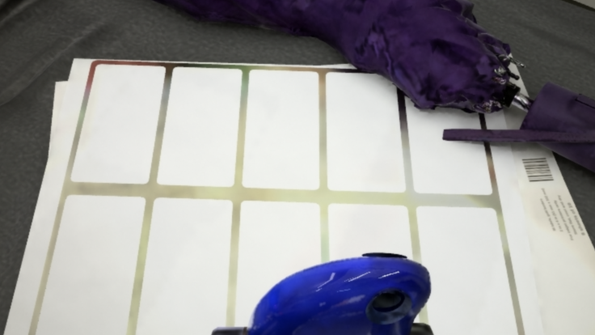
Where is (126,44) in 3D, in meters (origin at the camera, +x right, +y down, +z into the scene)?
(-0.117, -0.084, 0.511)

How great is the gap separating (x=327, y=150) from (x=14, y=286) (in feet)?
0.643

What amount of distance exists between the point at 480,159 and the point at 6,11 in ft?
1.111

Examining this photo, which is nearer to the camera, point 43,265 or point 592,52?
point 43,265

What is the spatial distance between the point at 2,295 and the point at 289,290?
32.0 centimetres

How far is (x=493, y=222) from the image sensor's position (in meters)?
0.433

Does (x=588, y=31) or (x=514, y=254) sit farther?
(x=588, y=31)

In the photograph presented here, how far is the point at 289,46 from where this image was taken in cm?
51.7

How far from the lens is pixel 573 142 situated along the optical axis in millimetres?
444

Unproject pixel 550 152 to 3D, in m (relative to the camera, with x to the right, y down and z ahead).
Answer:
(0.158, -0.009, 0.468)

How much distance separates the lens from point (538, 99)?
0.450 m

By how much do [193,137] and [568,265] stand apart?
232 millimetres

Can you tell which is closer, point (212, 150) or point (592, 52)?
point (212, 150)

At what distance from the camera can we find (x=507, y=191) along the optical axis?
44.7 cm

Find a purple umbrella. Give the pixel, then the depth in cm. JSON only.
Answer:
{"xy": [350, 4], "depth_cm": 48.7}

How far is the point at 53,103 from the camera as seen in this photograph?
1.552 feet

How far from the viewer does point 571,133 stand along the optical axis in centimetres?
44.3

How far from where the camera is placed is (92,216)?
42.2cm
